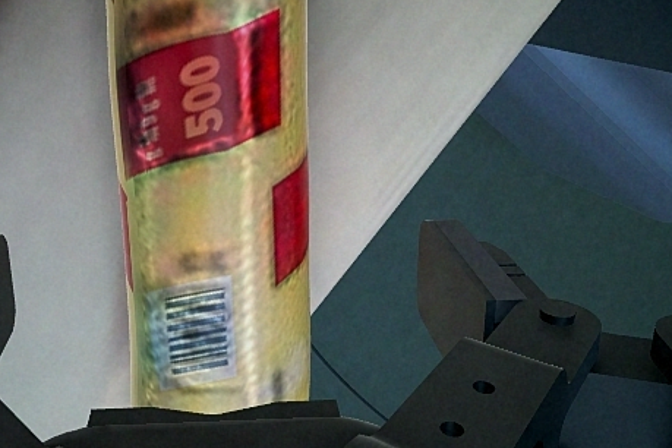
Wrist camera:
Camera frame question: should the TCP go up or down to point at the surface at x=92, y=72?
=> up
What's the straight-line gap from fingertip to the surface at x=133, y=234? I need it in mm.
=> 59
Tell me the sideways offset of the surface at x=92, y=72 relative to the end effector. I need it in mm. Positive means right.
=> -40
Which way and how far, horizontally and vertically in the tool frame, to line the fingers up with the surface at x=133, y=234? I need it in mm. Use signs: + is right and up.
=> -24, -16
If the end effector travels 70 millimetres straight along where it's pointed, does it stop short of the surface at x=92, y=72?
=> Yep
